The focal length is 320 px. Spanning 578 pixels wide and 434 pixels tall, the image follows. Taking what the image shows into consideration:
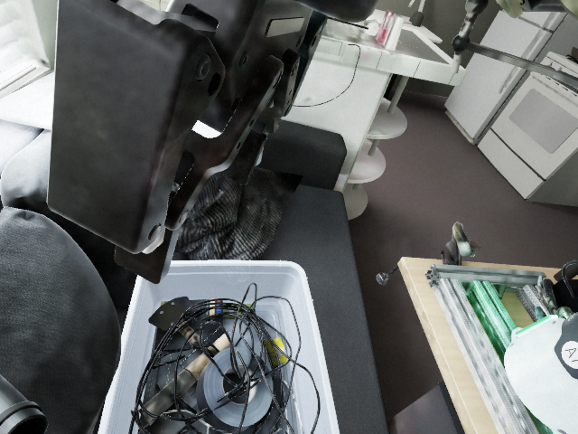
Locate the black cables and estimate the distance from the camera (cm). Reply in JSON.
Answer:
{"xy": [225, 306], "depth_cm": 82.0}

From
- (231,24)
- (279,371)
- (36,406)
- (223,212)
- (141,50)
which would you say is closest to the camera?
(141,50)

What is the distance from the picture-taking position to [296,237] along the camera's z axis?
1.111 m

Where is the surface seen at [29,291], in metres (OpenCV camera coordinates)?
(-0.373, 0.107, 0.463)

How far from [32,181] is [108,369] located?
34.2cm

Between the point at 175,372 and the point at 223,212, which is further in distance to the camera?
the point at 223,212

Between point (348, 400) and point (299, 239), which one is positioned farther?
point (299, 239)

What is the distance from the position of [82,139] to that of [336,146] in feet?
4.038

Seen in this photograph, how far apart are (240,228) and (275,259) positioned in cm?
17.9

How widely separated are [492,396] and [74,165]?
63.7cm

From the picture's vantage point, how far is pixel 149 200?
0.255 feet

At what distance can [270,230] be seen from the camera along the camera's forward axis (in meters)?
1.023

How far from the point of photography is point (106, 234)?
0.277 ft

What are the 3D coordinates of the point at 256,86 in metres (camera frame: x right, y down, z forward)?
(-0.011, -0.043, 0.107)

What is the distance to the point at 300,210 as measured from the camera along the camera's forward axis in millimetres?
1218

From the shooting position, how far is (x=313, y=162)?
4.221 feet

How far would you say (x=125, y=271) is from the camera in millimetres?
758

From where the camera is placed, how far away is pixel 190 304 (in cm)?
80.1
